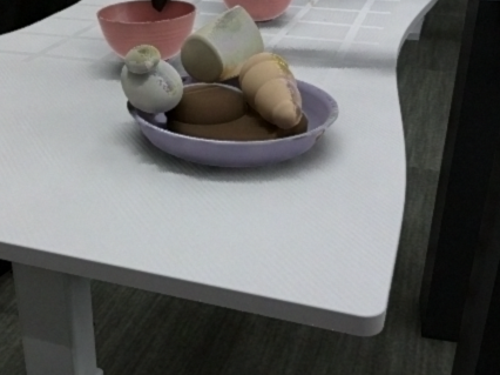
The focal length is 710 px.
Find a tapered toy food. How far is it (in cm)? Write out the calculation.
Location: (279, 94)
Opposite edges: (249, 103), (295, 80)
Span in pixels = sqrt((295 - 249)^2 + (103 - 80)^2) = 51 px
True span: about 4.6 cm
Distance from the camera = focal length * true span / span in pixels = 710 * 4.6 / 51 = 64.0 cm
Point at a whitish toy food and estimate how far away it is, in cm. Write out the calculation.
Location: (153, 88)
Opposite edges: (125, 55), (171, 107)
Span in pixels = sqrt((171 - 125)^2 + (107 - 55)^2) = 69 px
True span: about 6.1 cm
Distance from the camera = focal length * true span / span in pixels = 710 * 6.1 / 69 = 62.8 cm
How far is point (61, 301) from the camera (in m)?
0.655
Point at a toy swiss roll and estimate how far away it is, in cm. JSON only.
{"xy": [237, 33], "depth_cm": 69.4}
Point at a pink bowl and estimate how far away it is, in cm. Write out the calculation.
Location: (265, 1)
Opposite edges: (223, 0), (291, 0)
Span in pixels = 291 - 223 = 68 px
True span: about 9.8 cm
Distance from the camera = focal length * true span / span in pixels = 710 * 9.8 / 68 = 102.3 cm
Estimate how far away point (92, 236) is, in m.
0.512
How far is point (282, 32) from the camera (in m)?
0.996
